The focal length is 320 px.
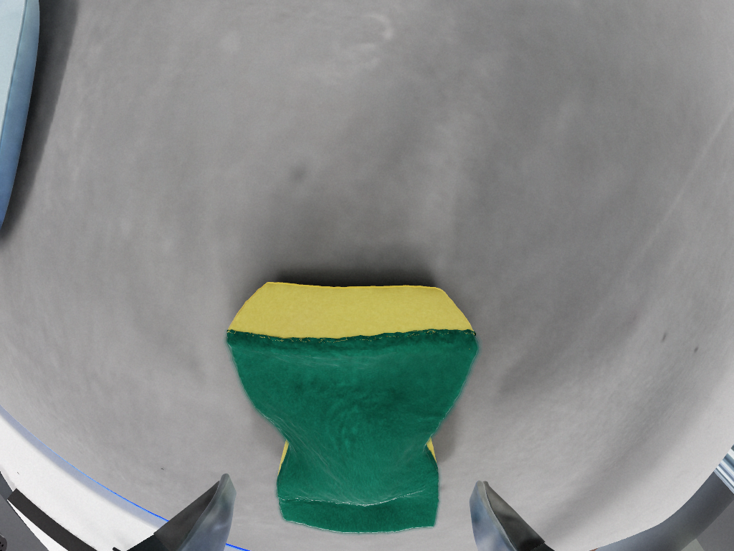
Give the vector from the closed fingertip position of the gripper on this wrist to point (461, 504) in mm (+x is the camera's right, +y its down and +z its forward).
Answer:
(60, 55, 54)

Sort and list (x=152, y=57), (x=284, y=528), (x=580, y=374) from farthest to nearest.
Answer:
(x=284, y=528) → (x=580, y=374) → (x=152, y=57)

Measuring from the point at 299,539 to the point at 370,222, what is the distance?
0.206 meters

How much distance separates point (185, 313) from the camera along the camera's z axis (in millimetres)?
109

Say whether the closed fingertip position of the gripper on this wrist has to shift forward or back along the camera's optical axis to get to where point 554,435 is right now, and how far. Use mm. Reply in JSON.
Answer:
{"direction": "forward", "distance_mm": 39}

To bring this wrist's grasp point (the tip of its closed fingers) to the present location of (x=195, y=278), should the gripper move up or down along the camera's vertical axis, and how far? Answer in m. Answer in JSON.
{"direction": "up", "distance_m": 0.077}

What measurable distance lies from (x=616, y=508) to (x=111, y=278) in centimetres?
40.5

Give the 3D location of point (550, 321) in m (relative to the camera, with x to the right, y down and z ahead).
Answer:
(0.073, 0.018, 0.111)

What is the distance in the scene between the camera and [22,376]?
0.411 feet

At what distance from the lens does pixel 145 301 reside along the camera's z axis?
108mm

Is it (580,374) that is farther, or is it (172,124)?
(580,374)

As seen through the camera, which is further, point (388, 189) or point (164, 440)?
point (164, 440)

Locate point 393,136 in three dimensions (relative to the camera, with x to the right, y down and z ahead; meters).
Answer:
(0.008, -0.043, 0.092)

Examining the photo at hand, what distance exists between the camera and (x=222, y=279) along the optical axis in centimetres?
10.5

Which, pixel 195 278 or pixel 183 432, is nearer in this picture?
pixel 195 278

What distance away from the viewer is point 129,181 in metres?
0.093

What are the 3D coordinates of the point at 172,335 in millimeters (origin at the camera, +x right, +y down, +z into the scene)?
(-79, 24, 112)

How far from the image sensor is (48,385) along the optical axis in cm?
12.5

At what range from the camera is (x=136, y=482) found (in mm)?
148

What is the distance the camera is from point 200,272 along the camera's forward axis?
0.104 meters

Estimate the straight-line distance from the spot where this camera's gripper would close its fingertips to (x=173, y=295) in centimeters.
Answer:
10.0

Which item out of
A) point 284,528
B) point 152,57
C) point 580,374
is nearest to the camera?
point 152,57

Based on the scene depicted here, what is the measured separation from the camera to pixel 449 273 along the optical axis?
0.105m

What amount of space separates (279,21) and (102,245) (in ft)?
0.359

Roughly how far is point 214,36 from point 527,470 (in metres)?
0.245

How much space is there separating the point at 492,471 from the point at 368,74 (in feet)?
0.607
